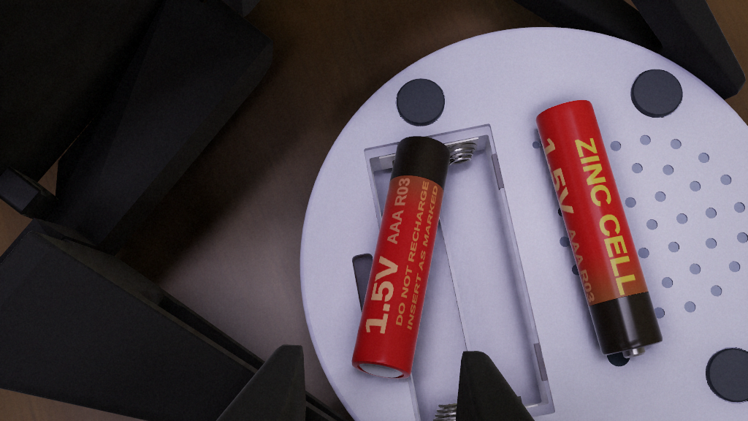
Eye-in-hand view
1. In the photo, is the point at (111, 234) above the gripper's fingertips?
yes
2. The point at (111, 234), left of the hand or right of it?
left
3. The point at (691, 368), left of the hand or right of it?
right
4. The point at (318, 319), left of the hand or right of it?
left
